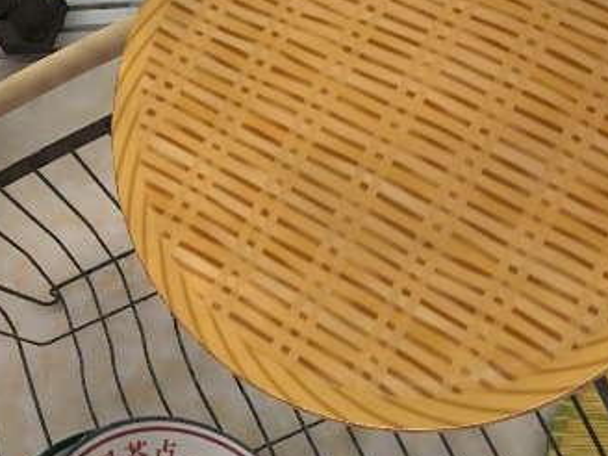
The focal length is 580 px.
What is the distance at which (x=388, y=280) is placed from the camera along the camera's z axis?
0.504ft

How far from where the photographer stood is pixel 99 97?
512mm

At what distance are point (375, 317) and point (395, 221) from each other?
1.03 inches

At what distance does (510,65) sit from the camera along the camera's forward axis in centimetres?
14.7

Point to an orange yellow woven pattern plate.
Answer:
[523,165]

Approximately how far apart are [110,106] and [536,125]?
17.43 inches

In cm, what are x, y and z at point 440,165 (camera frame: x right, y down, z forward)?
(3.6, -1.7, 15.2)

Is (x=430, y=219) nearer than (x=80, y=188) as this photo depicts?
Yes

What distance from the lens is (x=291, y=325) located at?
158mm

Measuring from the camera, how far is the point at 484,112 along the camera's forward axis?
149mm

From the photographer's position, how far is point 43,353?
16.96 inches

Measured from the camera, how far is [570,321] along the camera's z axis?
13.4 centimetres

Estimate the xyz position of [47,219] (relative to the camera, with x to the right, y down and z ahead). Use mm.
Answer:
(-222, -6, 473)

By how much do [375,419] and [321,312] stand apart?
33mm

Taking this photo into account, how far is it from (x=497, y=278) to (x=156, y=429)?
24.9 centimetres

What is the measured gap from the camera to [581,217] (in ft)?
0.454
